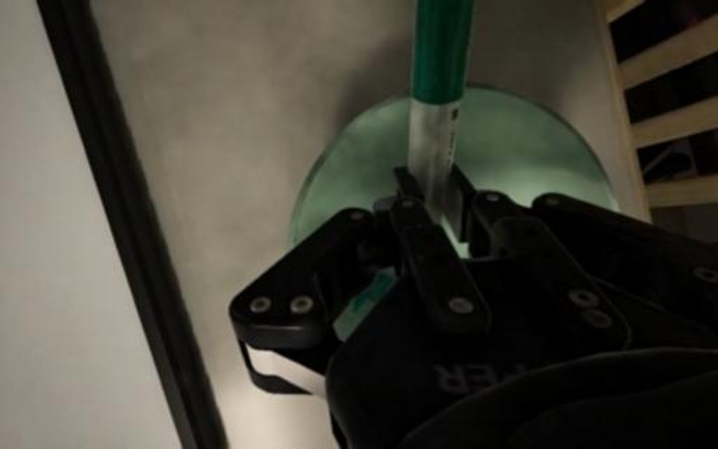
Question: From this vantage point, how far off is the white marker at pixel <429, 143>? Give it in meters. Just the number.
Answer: 0.14

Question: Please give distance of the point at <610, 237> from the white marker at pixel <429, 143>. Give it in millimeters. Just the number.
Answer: 68

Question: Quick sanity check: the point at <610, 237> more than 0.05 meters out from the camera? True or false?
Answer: True.

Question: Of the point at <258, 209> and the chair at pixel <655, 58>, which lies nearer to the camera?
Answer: point at <258, 209>

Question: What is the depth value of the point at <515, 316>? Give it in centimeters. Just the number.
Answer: 8

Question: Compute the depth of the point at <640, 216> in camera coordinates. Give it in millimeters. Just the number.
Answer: 245

